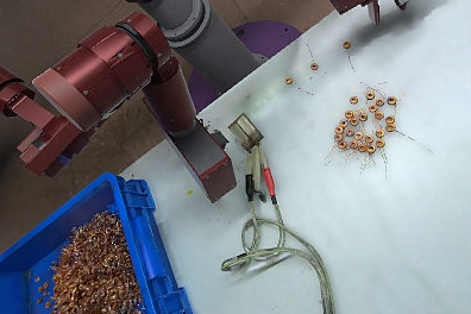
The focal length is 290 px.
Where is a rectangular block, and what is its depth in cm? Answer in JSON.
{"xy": [246, 139], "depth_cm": 53.7}
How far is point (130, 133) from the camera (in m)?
1.733
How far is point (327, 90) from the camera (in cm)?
51.1
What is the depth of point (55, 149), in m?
0.487
